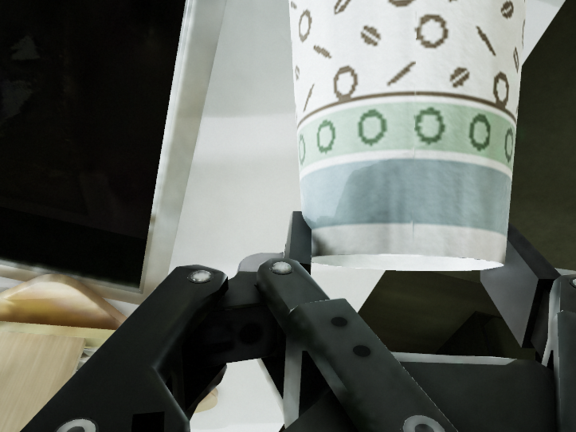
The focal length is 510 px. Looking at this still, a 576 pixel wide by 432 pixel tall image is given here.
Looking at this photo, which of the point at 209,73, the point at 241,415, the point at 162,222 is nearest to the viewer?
the point at 209,73

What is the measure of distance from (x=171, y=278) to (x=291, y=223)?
0.049 m

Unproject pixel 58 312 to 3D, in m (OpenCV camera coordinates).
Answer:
(-0.183, 0.077, 0.410)

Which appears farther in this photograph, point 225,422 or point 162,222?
point 225,422

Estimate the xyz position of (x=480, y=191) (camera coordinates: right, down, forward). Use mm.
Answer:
(51, -6, 134)

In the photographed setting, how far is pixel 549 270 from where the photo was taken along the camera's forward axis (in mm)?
131

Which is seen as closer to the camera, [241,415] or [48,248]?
[48,248]

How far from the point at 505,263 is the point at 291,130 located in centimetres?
17.2

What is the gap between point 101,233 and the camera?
428mm

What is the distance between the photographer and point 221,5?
24.8cm

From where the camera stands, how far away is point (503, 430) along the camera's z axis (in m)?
0.080

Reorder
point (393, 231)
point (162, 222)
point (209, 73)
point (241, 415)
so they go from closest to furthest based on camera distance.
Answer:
point (393, 231)
point (209, 73)
point (162, 222)
point (241, 415)

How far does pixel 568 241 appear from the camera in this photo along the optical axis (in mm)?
1550

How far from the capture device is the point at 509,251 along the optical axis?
146 millimetres

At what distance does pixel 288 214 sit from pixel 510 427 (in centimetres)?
26.5

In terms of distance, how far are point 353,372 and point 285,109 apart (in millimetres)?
222

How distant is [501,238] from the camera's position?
0.461ft

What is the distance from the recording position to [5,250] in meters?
0.390

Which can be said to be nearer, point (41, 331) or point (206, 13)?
point (206, 13)

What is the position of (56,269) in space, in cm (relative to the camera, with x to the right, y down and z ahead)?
(-17.7, 4.0, 39.1)

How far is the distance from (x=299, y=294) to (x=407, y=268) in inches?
3.36

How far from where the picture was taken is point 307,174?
0.498ft

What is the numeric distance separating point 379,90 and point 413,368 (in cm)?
7.3
